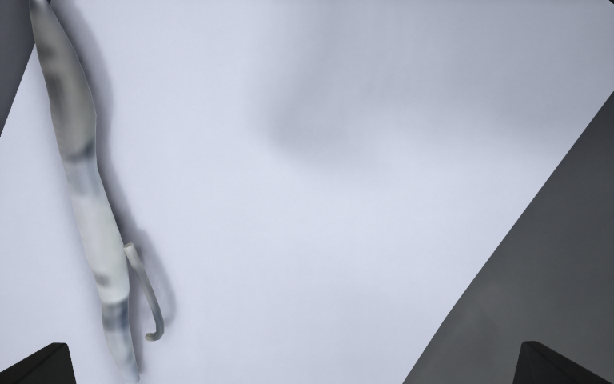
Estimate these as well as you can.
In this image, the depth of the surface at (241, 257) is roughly 20 centimeters.
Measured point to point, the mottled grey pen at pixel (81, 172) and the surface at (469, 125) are 12 centimeters apart.
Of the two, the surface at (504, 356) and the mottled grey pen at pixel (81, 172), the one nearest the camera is the mottled grey pen at pixel (81, 172).
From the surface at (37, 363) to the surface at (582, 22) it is 17 centimeters.
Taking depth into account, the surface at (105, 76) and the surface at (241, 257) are 7 centimeters apart.
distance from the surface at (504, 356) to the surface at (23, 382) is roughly 19 centimeters
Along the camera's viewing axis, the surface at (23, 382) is 9 centimeters out.
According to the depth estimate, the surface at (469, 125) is 18 centimeters from the camera.
